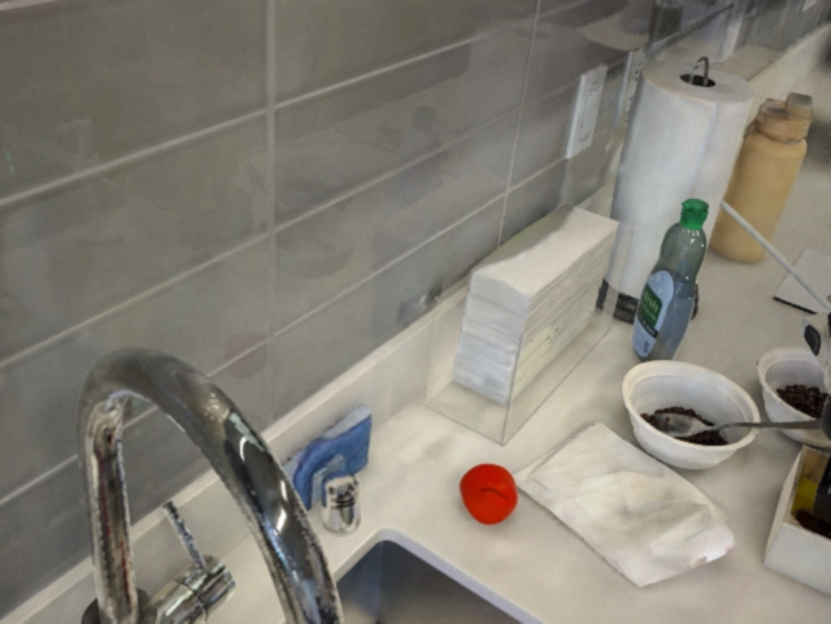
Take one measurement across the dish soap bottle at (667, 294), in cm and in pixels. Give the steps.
True size: about 6.9 cm
Edge pixels: (642, 288), (694, 301)
Apparent size = sqrt((694 - 642)^2 + (301 - 288)^2) = 54 px
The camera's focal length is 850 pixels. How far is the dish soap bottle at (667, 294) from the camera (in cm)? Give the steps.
Depth = focal length * true size / apparent size = 850 * 6.9 / 54 = 108.6 cm
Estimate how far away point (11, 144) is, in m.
0.461
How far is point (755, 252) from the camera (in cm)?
135.4
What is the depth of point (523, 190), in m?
1.059
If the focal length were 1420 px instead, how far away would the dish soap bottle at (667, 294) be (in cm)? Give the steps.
Depth = focal length * true size / apparent size = 1420 * 6.9 / 54 = 181.4 cm
